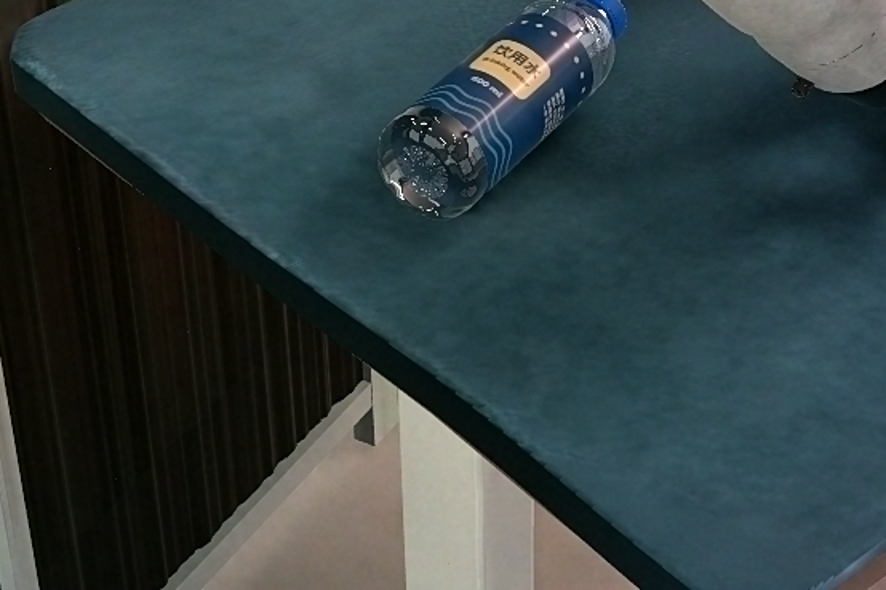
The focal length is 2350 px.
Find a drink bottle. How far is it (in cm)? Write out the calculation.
Location: (490, 122)
Endpoints: (460, 63), (536, 145)
Apparent size = sqrt((536 - 460)^2 + (145 - 63)^2) = 112 px
Real size ≈ 6.8 cm
Depth = focal length * real size / apparent size = 2350 * 6.8 / 112 = 142.7 cm
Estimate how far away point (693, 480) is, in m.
1.212
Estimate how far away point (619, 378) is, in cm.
128.1
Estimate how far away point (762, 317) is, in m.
1.319
